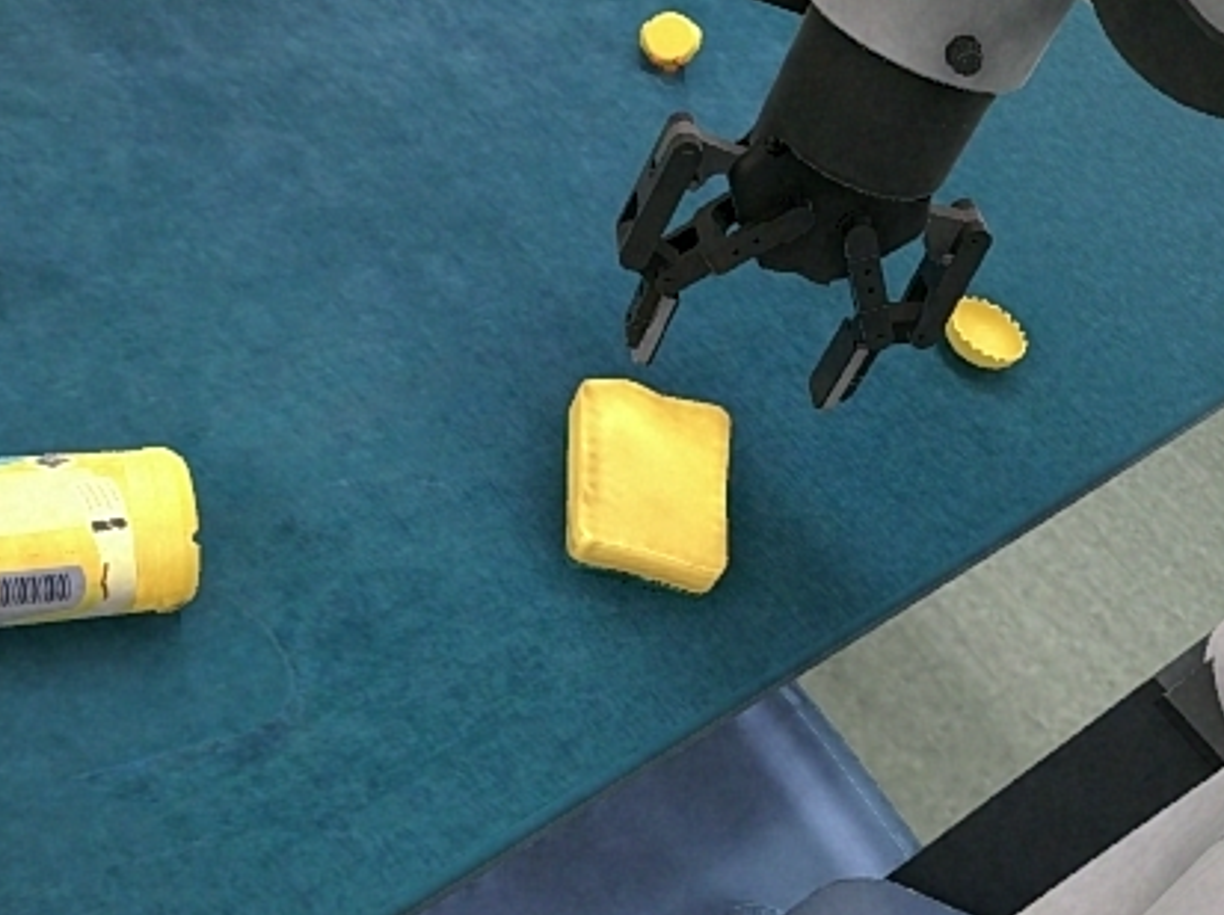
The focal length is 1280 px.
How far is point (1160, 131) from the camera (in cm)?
101.0
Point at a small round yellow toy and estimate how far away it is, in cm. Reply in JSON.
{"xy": [665, 45], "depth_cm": 81.0}
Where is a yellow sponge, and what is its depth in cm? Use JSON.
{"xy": [635, 445], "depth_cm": 58.2}
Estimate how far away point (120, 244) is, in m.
0.59
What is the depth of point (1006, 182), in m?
0.89
